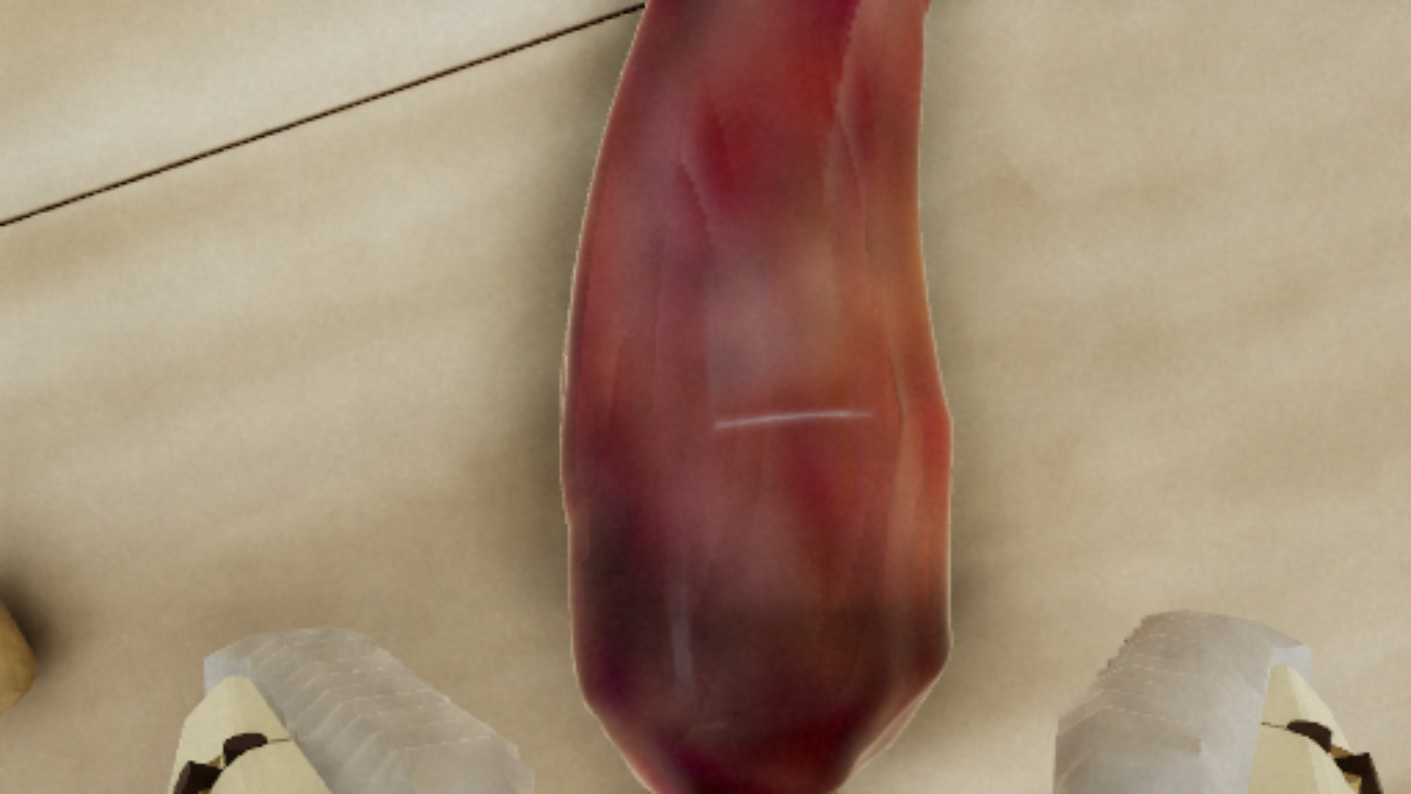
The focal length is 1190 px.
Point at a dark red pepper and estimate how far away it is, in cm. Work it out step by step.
Location: (789, 409)
Endpoints: (562, 397), (945, 397)
Apparent size = 945 − 562 = 383 px
Real size ≈ 4.5 cm
Distance from the camera = focal length × real size ÷ apparent size = 1190 × 4.5 ÷ 383 = 14.0 cm
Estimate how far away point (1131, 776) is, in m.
0.07
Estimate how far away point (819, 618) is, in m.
0.13
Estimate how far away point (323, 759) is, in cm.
8.1
